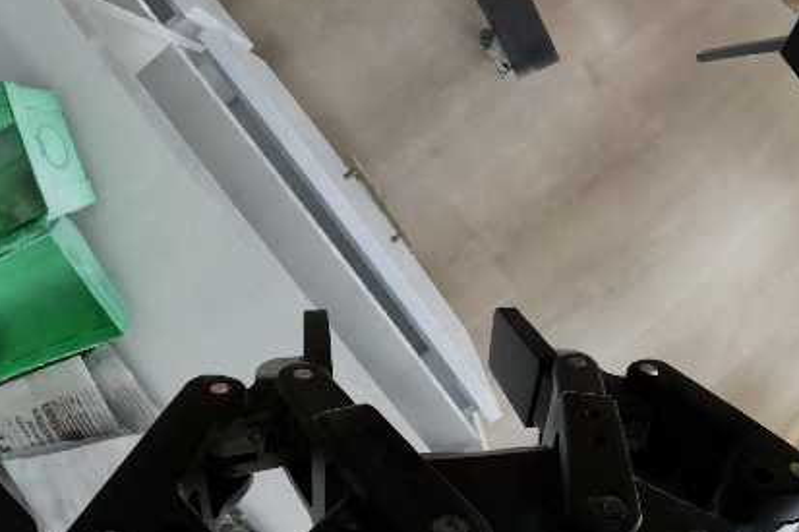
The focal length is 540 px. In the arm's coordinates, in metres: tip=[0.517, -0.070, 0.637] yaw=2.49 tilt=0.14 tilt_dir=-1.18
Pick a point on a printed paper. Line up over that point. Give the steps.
Printed paper: pixel (59, 420)
Going straight down, the gripper lands at: (381, 172)
Error right in the image ≈ -0.215 m
Error up in the image ≈ -0.116 m
Image right, in the arm's axes = (cos(yaw), sin(yaw)) = (cos(2.49), sin(2.49)) = (-0.795, 0.606)
Image up, in the arm's axes = (-sin(yaw), cos(yaw)) = (-0.606, -0.795)
Move = error right × image right + error up × image up = -0.215 × (-0.795, 0.606) + (-0.116) × (-0.606, -0.795) = (0.241, -0.038) m
New position = tip + move = (0.517, -0.070) + (0.241, -0.038) = (0.758, -0.108) m
Length of the move = √(0.241² + (-0.038)²) = 0.244 m
Lined up to begin with (within 0.02 m)? 0.244 ≥ 0.02, so no
